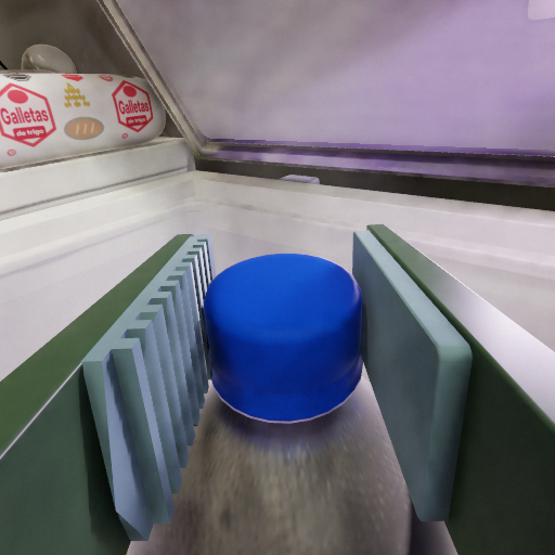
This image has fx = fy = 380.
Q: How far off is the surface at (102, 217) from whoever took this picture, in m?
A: 0.435
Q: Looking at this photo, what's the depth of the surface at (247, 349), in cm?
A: 6.0
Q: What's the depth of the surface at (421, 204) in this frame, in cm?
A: 36.0
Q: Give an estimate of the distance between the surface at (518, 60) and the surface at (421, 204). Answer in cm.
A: 13.5
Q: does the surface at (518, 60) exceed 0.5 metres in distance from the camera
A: No.
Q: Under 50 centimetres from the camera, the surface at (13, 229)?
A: Yes.
